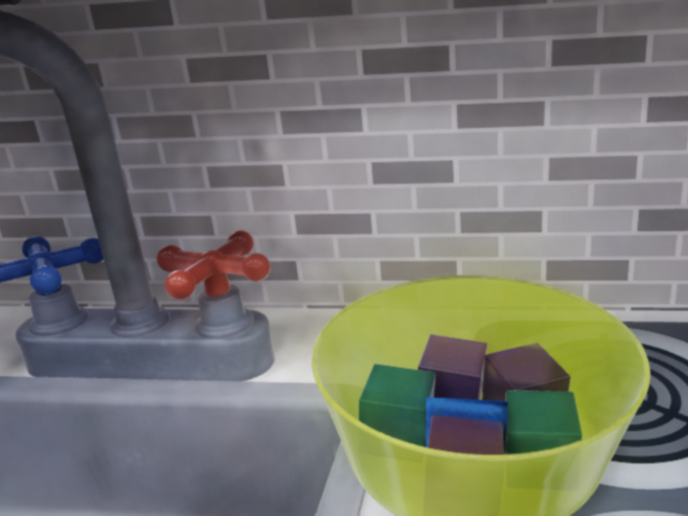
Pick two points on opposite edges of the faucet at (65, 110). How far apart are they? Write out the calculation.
Physical size: about 12.7 cm
Opposite edges: (19, 16), (150, 282)
Size in the image = sqrt((150 - 19)^2 + (282 - 16)^2) = 297 px
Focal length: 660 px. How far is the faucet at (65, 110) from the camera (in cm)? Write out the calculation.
Distance from the camera = focal length * physical size / size in the image = 660 * 12.7 / 297 = 28.2 cm
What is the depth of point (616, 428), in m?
0.20
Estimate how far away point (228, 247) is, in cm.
31.9
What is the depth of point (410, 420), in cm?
24.4
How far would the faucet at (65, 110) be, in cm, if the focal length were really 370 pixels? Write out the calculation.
Distance from the camera = focal length * physical size / size in the image = 370 * 12.7 / 297 = 15.8 cm
